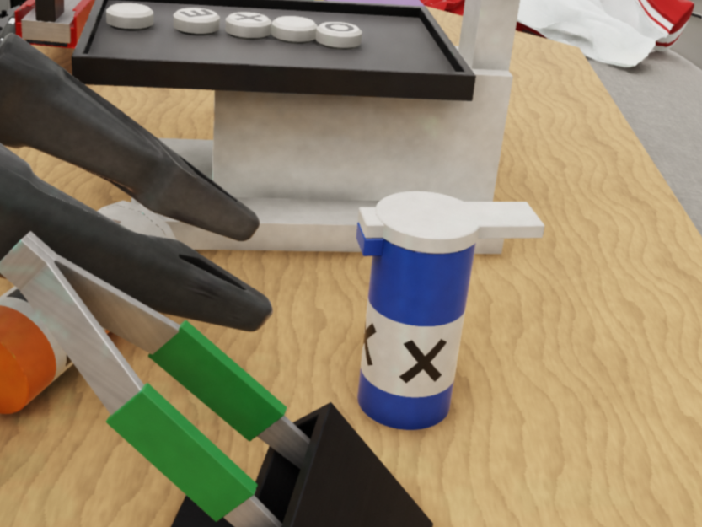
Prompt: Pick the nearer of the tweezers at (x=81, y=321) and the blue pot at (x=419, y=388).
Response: the tweezers

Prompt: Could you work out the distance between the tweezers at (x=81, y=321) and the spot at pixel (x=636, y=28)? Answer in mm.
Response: 634mm

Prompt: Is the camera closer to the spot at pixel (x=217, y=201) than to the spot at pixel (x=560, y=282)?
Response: yes

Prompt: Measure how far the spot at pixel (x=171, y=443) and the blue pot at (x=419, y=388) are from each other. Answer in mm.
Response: 94mm

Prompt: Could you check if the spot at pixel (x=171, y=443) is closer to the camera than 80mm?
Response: no

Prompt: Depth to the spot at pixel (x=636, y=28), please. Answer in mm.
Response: 725mm

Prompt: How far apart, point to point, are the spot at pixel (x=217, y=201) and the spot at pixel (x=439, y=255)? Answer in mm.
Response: 63mm

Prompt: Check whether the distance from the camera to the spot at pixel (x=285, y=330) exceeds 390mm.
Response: no

